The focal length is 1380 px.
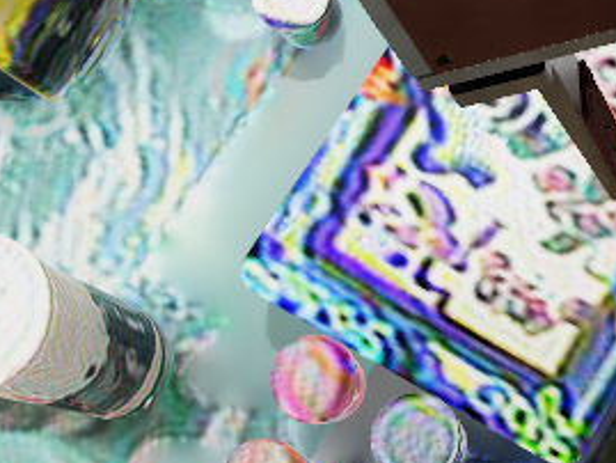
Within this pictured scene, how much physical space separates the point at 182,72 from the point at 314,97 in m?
0.062

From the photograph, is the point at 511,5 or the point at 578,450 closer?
the point at 511,5

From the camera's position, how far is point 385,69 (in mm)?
532

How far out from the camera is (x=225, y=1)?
1.979ft

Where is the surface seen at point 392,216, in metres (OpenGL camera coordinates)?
(0.032, 0.006, -0.519)

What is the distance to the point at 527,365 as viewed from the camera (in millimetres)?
496

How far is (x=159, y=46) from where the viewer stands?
0.607 meters

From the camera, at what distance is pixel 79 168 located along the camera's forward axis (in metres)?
0.605

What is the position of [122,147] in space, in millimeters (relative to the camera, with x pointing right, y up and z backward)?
(-79, 36, -601)

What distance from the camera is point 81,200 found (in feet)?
1.970

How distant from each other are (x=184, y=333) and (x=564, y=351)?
0.532 ft

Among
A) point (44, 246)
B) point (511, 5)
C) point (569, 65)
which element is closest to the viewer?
point (511, 5)

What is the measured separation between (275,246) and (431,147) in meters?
0.070

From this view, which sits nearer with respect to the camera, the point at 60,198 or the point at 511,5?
the point at 511,5

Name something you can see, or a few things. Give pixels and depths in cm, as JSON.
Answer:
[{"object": "white-capped paint bottle", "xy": [127, 386], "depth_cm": 53.4}]

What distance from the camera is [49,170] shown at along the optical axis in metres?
0.609

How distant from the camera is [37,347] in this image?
1.502 feet

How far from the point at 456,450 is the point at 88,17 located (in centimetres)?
24.2
